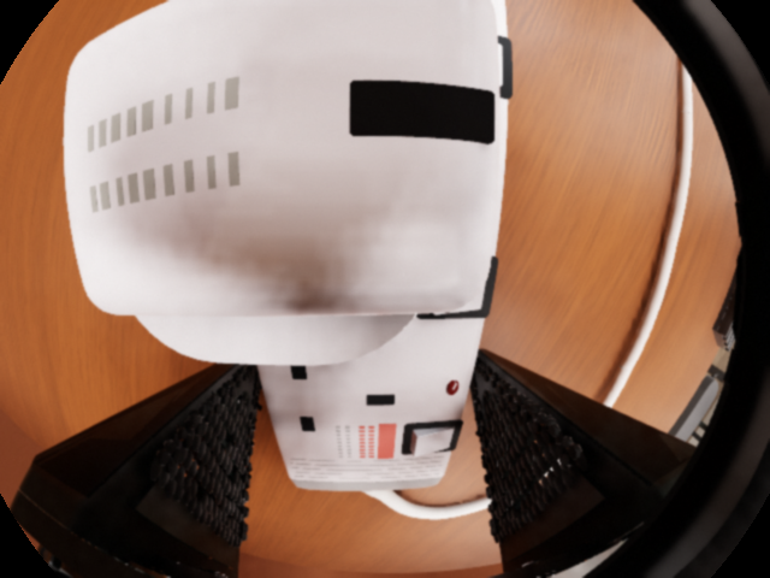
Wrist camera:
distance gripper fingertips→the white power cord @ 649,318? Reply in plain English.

Distance from the fingertips to the white power cord @ 649,318: 6.4 inches.

